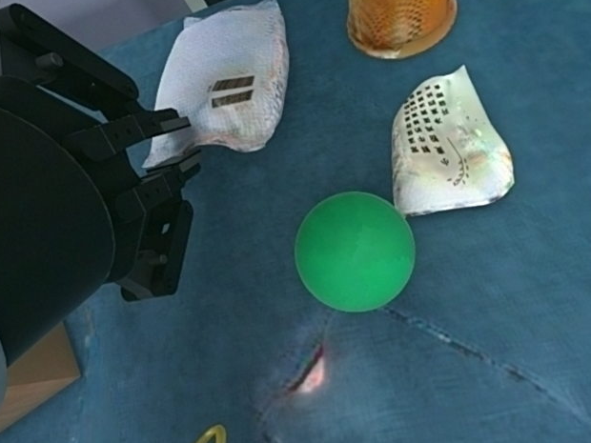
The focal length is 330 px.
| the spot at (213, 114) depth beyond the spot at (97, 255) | 114 mm. |
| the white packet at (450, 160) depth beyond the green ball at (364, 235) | 50 mm. |
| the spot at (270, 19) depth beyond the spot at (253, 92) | 51 mm. |
